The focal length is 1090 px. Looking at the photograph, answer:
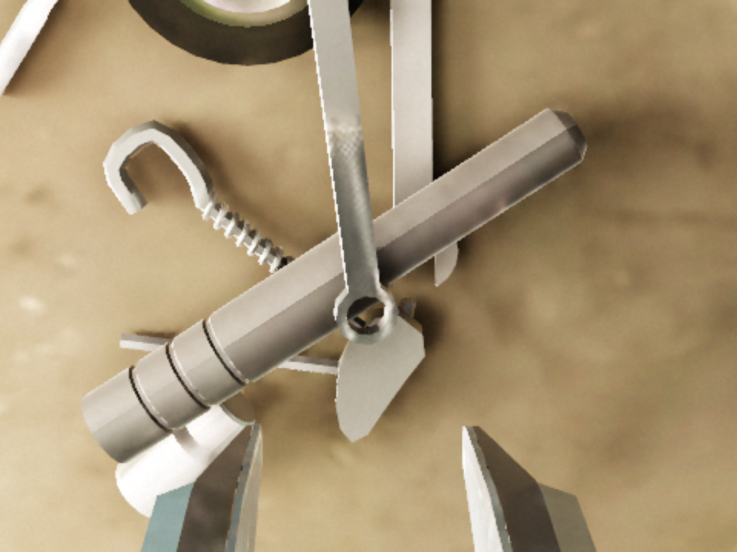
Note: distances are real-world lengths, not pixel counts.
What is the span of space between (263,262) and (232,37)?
6.0cm

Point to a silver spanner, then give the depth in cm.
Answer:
[406,95], 25.5 cm

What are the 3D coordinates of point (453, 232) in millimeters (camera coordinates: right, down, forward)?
(20, -10, 253)

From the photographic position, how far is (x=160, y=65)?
0.256 metres

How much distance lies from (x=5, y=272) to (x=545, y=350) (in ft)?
0.466

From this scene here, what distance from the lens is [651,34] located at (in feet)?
0.842

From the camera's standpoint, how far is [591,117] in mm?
265

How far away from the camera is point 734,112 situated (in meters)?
0.265

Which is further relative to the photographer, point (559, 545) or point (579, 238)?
point (579, 238)

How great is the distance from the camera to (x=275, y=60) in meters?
0.236

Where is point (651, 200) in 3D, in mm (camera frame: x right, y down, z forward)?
(71, -19, 274)

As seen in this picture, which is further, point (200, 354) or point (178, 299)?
point (178, 299)

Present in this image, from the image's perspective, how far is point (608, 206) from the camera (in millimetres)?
274

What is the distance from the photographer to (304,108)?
0.261 metres

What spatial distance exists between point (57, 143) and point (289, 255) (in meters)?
0.063

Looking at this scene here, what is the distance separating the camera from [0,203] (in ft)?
0.880

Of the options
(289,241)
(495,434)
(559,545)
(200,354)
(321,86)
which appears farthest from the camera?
(495,434)

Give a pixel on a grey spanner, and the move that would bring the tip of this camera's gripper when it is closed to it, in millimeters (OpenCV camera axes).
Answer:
(352, 218), offset (-3, -41, 51)

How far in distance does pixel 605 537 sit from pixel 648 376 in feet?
0.176
